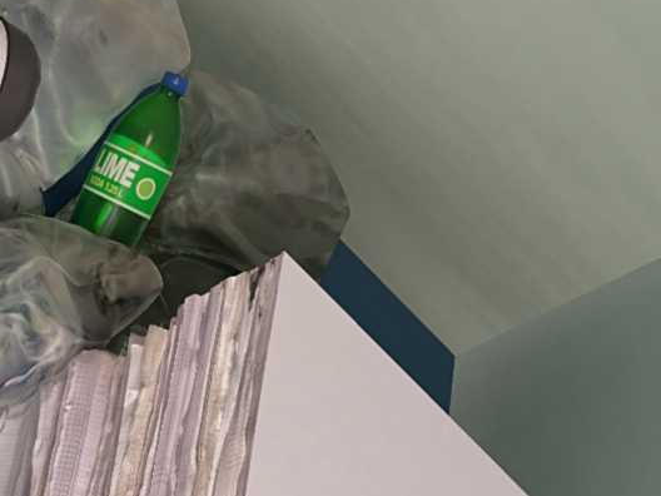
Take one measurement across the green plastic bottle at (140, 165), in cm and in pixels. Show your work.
True size: about 8.0 cm
Opposite edges: (102, 146), (168, 179)
Size in pixels = sqrt((168 - 102)^2 + (179 - 146)^2) = 74 px
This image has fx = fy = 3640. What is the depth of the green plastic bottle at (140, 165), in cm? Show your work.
Distance from the camera = focal length * true size / size in pixels = 3640 * 8.0 / 74 = 393.5 cm
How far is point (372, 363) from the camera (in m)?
3.62
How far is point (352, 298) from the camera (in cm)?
457.0
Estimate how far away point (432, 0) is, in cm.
432.0
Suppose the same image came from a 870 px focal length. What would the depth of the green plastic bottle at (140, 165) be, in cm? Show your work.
Distance from the camera = focal length * true size / size in pixels = 870 * 8.0 / 74 = 94.1 cm
